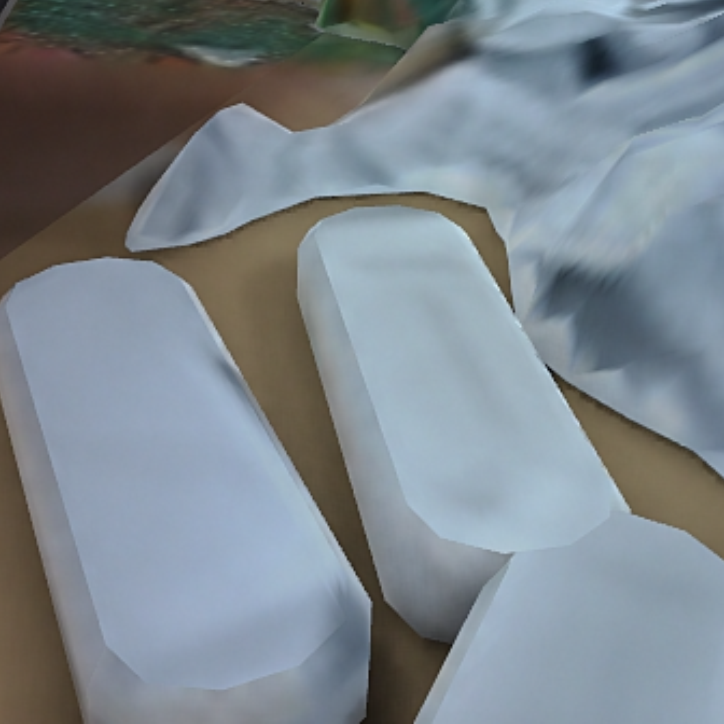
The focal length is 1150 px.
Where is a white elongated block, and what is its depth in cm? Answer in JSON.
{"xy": [460, 440], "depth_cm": 9.2}
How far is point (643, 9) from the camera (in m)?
0.177
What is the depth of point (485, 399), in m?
0.097
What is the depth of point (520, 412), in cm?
9.6
